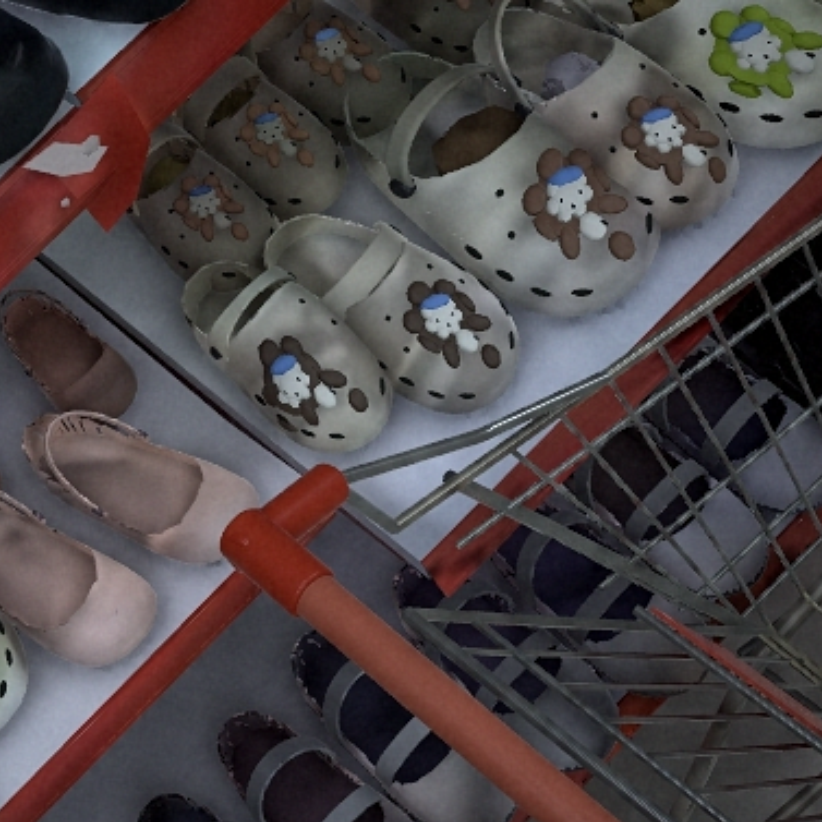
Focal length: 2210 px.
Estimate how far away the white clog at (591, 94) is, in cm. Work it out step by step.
True span ≈ 17.1 cm
Opposite edges: (486, 19), (731, 193)
Span in pixels = √((731 - 486)² + (193 - 19)²) = 301 px
Depth = focal length × true span / span in pixels = 2210 × 17.1 / 301 = 125.6 cm
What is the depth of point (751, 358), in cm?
160.2
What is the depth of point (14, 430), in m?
1.350
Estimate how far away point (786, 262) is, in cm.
158.5
